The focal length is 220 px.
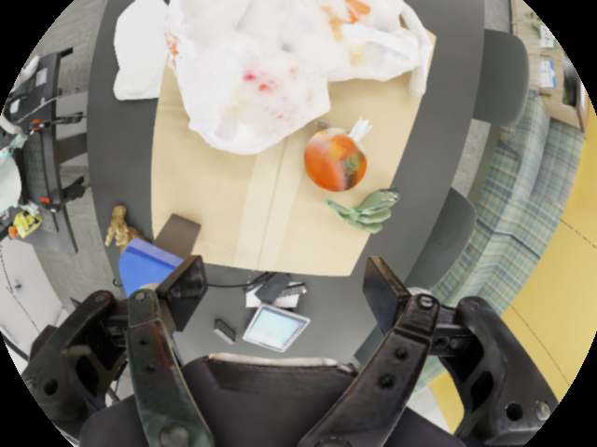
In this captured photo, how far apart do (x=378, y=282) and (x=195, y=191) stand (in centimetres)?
26.7

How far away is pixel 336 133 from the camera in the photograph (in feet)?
0.72

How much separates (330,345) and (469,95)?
1294 mm

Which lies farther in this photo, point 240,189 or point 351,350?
point 351,350

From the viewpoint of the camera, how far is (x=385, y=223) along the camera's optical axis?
2.275 feet

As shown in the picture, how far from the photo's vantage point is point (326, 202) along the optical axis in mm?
252

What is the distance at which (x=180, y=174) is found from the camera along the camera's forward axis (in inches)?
10.25

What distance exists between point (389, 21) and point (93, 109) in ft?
2.29

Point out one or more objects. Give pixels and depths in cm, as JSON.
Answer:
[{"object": "tablet", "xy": [283, 323], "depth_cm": 75.3}, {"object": "small dark block", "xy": [231, 338], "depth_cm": 79.7}, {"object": "brown plush toy", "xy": [120, 225], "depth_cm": 47.8}]

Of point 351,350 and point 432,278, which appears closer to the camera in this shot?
point 432,278

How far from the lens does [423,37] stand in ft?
0.58

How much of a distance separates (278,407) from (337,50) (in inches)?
9.81

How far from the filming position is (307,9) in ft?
0.44

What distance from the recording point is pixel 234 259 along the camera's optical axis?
13.38 inches

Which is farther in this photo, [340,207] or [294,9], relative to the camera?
[340,207]

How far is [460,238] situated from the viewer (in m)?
0.68

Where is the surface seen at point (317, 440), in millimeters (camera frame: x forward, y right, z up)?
(22, 3, -35)

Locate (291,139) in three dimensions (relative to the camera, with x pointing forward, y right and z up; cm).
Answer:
(26.6, -0.9, 10.8)
